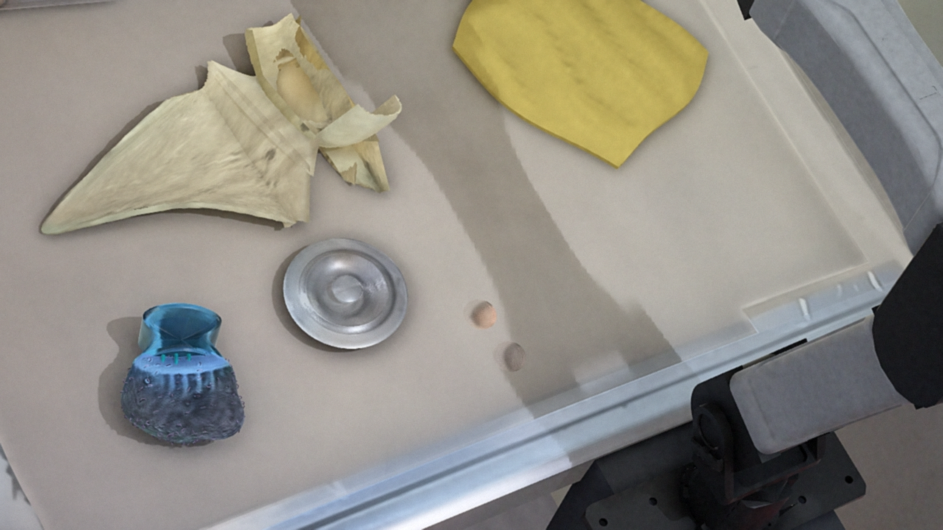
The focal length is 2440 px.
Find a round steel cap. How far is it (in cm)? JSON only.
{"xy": [358, 297], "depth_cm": 166.8}
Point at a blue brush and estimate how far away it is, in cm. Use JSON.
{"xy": [160, 383], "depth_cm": 157.0}
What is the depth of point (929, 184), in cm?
129.3
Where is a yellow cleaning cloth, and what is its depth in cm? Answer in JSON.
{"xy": [559, 59], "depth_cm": 180.4}
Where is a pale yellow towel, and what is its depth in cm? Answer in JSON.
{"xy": [199, 147], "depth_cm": 171.8}
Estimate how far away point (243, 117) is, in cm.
172.6
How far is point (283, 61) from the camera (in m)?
1.76
